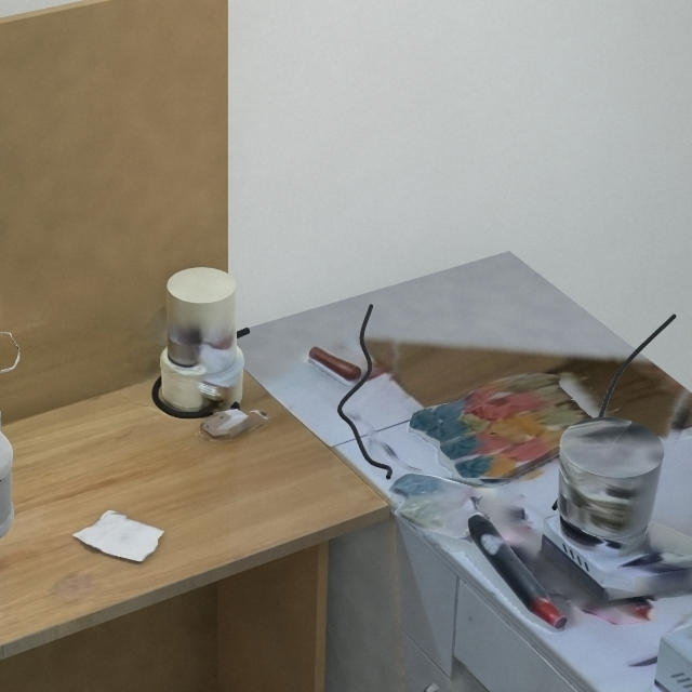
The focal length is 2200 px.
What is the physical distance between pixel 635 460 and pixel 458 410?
486 mm

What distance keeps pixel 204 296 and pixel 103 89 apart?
376 millimetres

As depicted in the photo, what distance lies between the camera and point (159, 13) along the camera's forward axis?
3.326 meters

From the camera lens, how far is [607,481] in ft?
10.213

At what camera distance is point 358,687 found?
3688mm

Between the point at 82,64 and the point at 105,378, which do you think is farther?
the point at 105,378

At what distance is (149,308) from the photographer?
11.794ft

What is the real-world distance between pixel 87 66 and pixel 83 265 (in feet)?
1.126

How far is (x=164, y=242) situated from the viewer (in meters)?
3.545

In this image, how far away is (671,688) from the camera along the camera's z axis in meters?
3.007

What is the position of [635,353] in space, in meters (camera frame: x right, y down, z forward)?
(0.480, 0.012, 3.650)

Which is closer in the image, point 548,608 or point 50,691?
point 548,608

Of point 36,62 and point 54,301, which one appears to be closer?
point 36,62

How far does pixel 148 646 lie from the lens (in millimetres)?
3974

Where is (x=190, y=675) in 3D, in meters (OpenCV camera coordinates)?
(-0.287, 0.610, 4.070)

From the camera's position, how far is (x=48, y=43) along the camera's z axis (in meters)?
3.248

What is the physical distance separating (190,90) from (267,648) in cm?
103.3
